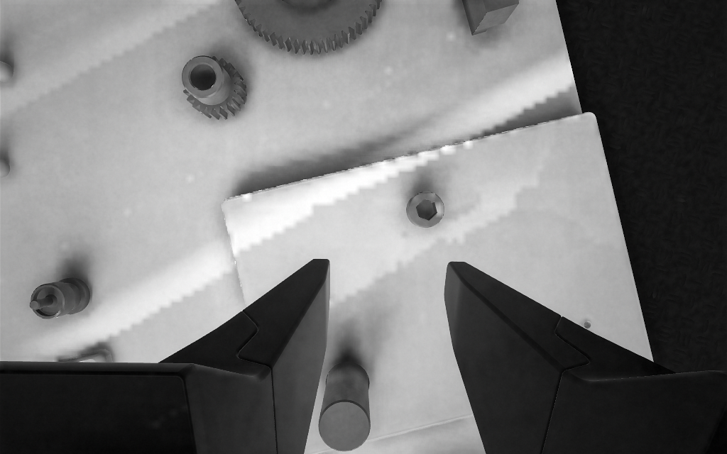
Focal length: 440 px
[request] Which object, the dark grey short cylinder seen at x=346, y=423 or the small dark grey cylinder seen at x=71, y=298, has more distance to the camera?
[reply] The small dark grey cylinder.
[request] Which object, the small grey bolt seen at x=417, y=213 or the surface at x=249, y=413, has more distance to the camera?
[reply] The small grey bolt seen at x=417, y=213.
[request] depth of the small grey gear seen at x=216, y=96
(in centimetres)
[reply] ~16.7 cm.
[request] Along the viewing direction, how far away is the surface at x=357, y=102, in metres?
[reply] ~0.185 m.
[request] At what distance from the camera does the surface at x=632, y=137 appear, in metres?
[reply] ~0.194 m.
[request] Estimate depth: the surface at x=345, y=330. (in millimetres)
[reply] ~172 mm.
